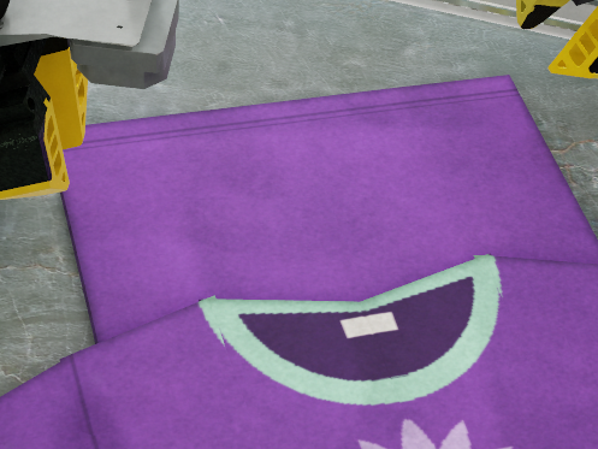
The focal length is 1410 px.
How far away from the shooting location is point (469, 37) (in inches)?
35.39

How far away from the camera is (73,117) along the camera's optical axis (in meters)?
0.706

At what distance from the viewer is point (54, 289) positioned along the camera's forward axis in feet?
2.394

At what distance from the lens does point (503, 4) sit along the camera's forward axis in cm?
93.0

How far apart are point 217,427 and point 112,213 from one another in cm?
14.8

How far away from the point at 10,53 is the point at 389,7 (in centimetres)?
34.7

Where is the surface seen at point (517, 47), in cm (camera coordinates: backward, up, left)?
(-89.8, 11.2, -13.9)

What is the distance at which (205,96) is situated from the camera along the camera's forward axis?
2.743 feet

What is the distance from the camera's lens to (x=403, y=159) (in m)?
0.813

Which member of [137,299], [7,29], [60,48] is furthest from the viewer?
[137,299]

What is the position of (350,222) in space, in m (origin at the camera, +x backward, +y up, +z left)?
(-0.777, 0.001, -0.028)

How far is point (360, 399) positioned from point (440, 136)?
19.9 cm

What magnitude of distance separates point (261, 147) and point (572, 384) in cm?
22.3

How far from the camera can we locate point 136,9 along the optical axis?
0.623m

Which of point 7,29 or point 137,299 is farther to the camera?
point 137,299

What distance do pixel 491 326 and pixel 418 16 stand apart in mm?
256

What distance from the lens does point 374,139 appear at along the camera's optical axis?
0.822 metres

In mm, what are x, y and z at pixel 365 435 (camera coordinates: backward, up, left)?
(-681, -102, -32)

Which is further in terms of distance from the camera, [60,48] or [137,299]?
[137,299]

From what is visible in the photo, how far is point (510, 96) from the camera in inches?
33.83

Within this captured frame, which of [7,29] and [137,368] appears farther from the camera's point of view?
[137,368]

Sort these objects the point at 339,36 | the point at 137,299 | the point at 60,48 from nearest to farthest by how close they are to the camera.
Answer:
1. the point at 60,48
2. the point at 137,299
3. the point at 339,36
